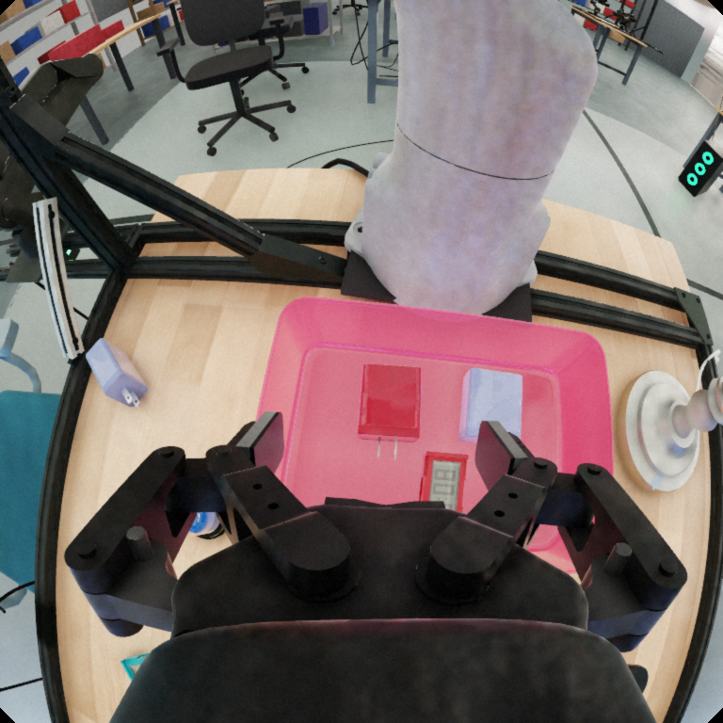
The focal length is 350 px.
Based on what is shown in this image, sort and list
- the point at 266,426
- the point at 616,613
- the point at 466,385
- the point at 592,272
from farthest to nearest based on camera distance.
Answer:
the point at 592,272
the point at 466,385
the point at 266,426
the point at 616,613

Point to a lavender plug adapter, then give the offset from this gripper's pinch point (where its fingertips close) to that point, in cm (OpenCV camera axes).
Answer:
[113, 374], offset (-22.8, -2.0, 10.0)

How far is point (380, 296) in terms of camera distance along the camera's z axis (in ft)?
0.94

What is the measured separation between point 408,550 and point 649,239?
0.56 metres

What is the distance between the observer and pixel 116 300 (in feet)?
1.08

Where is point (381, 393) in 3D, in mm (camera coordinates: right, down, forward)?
(15, 25, 260)

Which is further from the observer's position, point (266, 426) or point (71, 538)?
point (71, 538)

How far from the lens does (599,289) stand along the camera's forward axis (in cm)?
33.1

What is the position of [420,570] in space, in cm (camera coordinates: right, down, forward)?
(1.1, 4.0, 5.8)

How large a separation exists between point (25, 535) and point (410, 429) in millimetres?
852

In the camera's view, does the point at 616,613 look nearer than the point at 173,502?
Yes

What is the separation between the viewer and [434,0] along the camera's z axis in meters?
0.08

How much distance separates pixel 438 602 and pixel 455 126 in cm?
18.6

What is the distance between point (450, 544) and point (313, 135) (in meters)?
2.07

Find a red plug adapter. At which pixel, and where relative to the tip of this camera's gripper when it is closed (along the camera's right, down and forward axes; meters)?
(398, 400), offset (0.019, -0.002, 0.107)

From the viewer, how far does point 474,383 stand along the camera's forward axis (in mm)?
261

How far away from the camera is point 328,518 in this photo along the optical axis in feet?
0.25

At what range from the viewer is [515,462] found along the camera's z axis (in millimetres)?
105

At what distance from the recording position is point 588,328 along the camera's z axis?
1.025ft

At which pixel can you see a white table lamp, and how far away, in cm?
(661, 446), 23.5 cm
